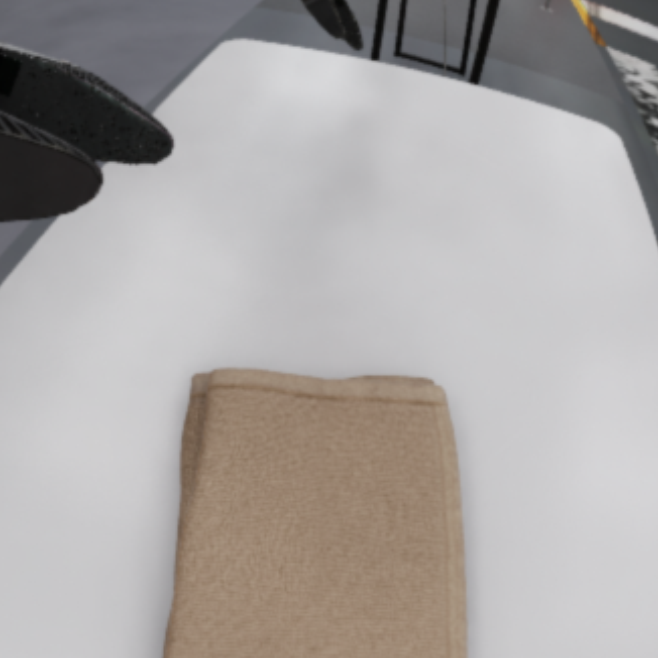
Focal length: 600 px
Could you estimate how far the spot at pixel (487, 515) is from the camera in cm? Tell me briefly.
Roughly 37.2 centimeters from the viewpoint.

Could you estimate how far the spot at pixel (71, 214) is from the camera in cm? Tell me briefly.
Roughly 51.0 centimeters from the viewpoint.

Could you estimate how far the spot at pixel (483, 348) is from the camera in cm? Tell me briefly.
Roughly 46.8 centimeters from the viewpoint.

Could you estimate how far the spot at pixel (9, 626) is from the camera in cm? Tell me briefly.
Roughly 27.4 centimeters from the viewpoint.

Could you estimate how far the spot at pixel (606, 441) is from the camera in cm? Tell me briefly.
Roughly 42.5 centimeters from the viewpoint.

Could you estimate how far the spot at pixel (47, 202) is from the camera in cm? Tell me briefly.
Roughly 9.8 centimeters from the viewpoint.

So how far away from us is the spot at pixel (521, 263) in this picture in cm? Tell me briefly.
Roughly 54.6 centimeters from the viewpoint.

